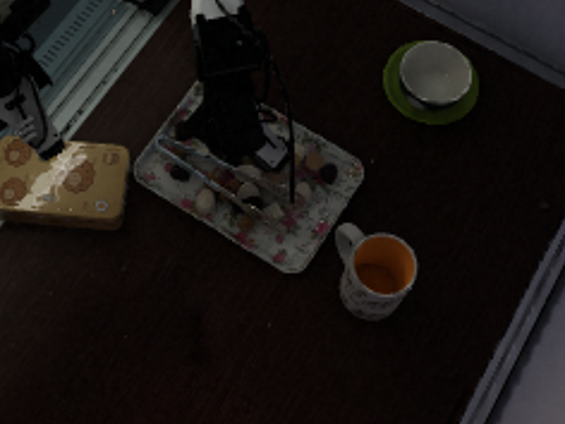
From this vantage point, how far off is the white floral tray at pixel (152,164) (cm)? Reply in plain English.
That's 144 centimetres.
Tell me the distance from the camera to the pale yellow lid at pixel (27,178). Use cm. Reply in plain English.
I'd say 136 centimetres.
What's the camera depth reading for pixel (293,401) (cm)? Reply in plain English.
Maybe 133 centimetres.
